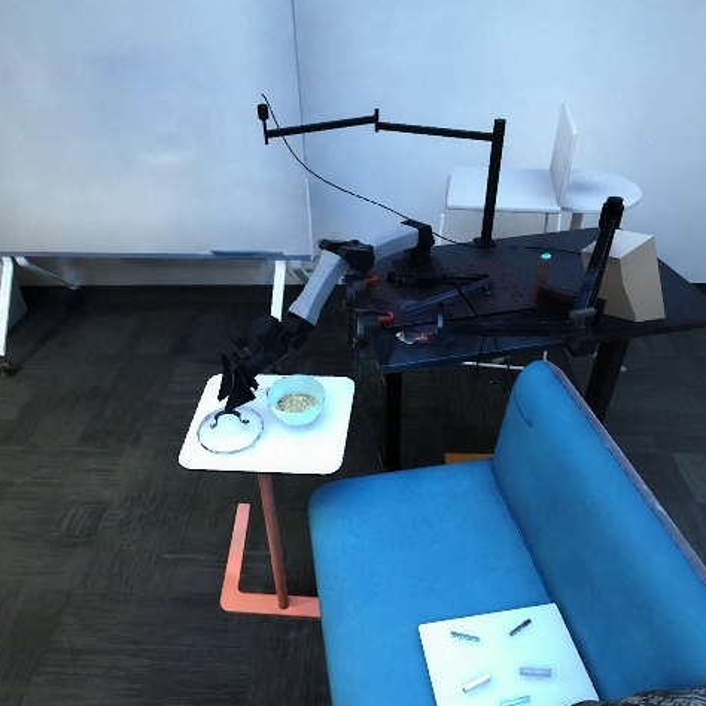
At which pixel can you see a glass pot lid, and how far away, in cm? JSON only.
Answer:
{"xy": [215, 432], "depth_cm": 142.4}

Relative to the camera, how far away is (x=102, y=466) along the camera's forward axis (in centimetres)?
220.5

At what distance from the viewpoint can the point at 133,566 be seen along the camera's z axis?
1855 millimetres

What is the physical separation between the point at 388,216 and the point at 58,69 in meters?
1.575

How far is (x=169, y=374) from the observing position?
104.22 inches

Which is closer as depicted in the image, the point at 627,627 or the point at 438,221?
the point at 627,627

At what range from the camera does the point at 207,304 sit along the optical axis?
10.243ft

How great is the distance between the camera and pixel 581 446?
1186mm

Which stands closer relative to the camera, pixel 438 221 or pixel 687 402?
pixel 687 402

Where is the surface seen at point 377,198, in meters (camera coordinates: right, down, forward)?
(0.125, -0.786, 2.935)

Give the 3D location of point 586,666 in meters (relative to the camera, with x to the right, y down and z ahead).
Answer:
(0.465, 0.625, 1.136)

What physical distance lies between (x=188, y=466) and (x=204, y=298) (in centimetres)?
193.9

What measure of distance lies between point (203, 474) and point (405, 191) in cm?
169.7

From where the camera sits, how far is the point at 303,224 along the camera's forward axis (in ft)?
8.044

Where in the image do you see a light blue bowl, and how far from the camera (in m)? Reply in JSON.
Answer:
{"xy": [300, 385], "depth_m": 1.526}

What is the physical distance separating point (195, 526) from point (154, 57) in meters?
1.700

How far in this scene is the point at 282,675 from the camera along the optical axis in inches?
61.92

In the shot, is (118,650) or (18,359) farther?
(18,359)

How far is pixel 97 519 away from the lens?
2010 millimetres
